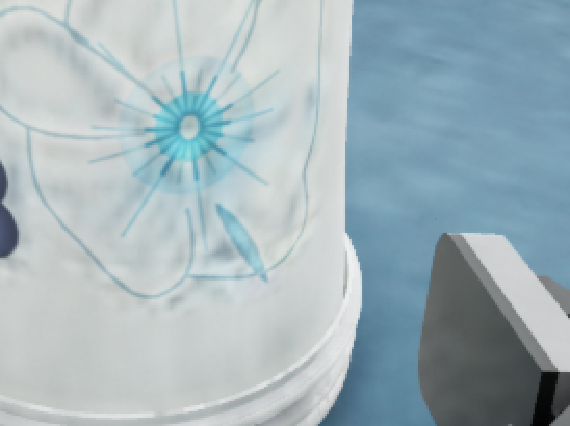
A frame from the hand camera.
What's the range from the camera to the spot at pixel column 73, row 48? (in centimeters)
Looks like 12.8 cm.
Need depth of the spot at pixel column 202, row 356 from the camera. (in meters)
Looks like 0.152 m.
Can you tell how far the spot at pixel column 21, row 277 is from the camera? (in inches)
The depth is 5.7 in.
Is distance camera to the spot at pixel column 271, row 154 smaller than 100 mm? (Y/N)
N.
